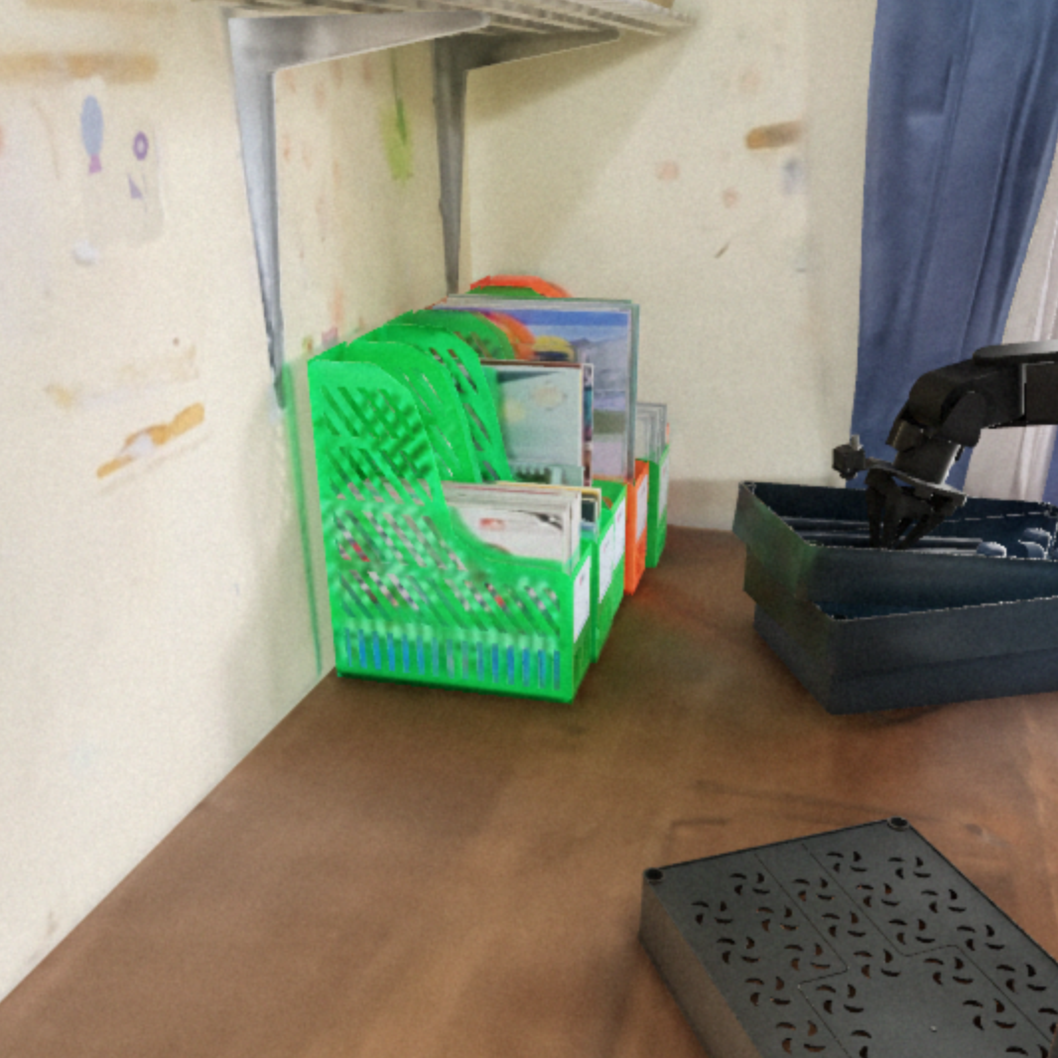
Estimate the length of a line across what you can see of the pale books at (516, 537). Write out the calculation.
True size ≈ 11.3 cm
Edge pixels: (454, 533), (565, 541)
Size in the image = sqrt((565 - 454)^2 + (541 - 533)^2) = 111 px
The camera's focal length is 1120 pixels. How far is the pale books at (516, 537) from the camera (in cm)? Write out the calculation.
Distance = focal length * true size / size in the image = 1120 * 11.3 / 111 = 114.0 cm
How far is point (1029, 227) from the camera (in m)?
1.290
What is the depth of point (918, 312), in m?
1.364
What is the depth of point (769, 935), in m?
0.753
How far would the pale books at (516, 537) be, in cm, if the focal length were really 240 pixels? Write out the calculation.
Distance = focal length * true size / size in the image = 240 * 11.3 / 111 = 24.4 cm
